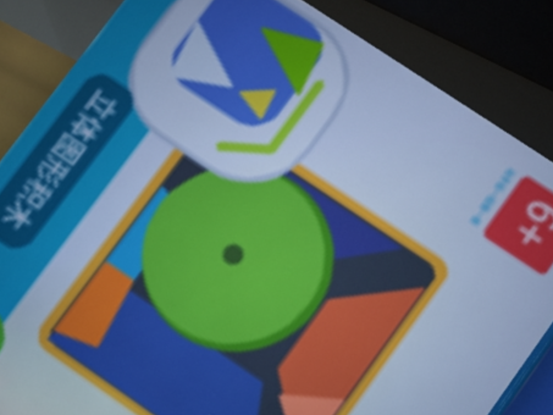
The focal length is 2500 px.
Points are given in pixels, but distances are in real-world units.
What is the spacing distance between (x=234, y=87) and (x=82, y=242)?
48 mm

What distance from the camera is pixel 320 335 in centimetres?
53.3

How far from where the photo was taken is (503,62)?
1.330 meters

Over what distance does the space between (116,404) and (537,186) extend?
0.334ft

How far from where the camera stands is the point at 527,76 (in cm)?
132.7

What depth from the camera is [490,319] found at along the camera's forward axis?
0.532 metres

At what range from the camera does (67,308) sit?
1.764ft

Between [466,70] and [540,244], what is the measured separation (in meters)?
0.835

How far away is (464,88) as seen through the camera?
4.577ft

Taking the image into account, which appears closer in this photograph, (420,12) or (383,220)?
(383,220)

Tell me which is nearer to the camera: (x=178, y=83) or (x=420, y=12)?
(x=178, y=83)

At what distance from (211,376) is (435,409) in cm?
4.8

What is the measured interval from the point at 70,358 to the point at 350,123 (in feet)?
0.261

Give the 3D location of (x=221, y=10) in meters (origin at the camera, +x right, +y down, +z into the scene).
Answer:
(-0.012, -0.044, 0.555)

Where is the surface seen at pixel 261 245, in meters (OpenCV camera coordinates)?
(-0.003, 0.008, 0.539)

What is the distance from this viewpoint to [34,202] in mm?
545

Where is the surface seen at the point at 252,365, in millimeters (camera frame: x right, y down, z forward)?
(-5, 34, 532)

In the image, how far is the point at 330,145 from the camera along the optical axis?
1.787ft

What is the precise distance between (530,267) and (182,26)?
9.4cm

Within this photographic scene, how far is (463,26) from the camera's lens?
1.336m

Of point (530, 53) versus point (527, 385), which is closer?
point (527, 385)
